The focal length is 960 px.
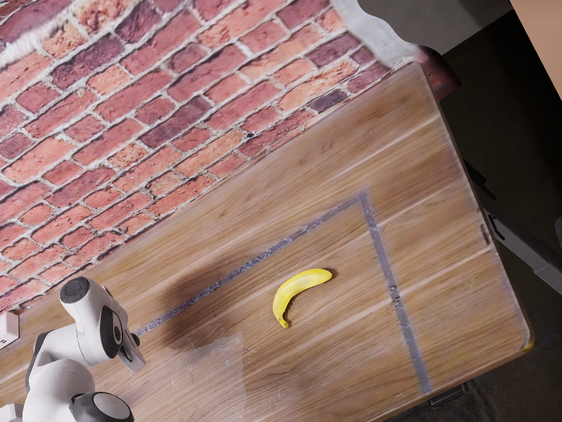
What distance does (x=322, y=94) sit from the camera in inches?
87.42

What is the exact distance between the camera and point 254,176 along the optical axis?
234.1 centimetres

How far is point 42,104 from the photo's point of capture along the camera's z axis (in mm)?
2088

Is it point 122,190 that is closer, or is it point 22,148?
point 22,148

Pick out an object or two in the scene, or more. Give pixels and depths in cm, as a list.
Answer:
- yellow banana (299, 279): 208.9 cm

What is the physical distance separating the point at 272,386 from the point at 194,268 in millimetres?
412

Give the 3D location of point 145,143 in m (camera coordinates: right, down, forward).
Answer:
(-0.315, -0.157, 2.236)

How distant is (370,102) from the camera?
7.240 feet

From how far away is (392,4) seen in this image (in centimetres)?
303.4

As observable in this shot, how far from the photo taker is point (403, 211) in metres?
2.036

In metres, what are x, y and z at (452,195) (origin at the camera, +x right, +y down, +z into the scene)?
(0.351, -0.031, 1.977)

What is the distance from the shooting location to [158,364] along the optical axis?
229.8cm

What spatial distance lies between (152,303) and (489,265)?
0.900m

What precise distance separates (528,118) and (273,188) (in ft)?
3.497

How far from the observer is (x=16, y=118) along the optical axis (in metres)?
2.109

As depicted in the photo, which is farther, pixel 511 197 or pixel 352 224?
pixel 511 197

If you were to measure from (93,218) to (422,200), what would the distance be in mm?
871

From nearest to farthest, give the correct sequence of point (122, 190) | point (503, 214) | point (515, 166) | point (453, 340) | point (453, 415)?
point (453, 340), point (503, 214), point (122, 190), point (453, 415), point (515, 166)
